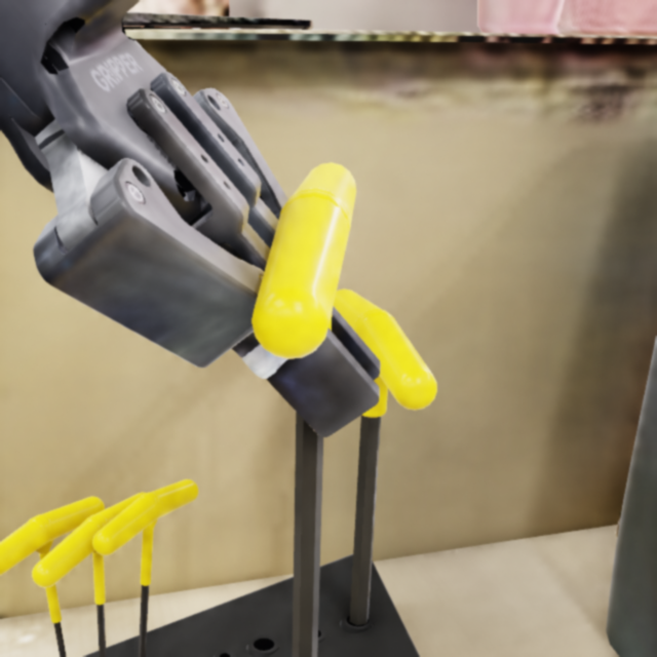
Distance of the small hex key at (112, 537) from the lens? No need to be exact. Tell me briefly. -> It's 43 centimeters away.
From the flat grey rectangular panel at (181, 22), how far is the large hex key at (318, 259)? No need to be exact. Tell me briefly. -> Straight line: 35 centimeters.
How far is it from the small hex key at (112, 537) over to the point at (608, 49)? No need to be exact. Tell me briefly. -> They're about 39 centimeters apart.
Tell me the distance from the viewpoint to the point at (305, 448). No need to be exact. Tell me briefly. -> Around 30 centimeters.
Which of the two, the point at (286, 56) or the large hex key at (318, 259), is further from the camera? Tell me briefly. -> Looks like the point at (286, 56).
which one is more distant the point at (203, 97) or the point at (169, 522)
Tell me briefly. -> I think the point at (169, 522).
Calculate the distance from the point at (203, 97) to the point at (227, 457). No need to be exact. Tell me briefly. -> Just about 32 centimeters.
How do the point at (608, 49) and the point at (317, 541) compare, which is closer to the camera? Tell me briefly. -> Going with the point at (317, 541).
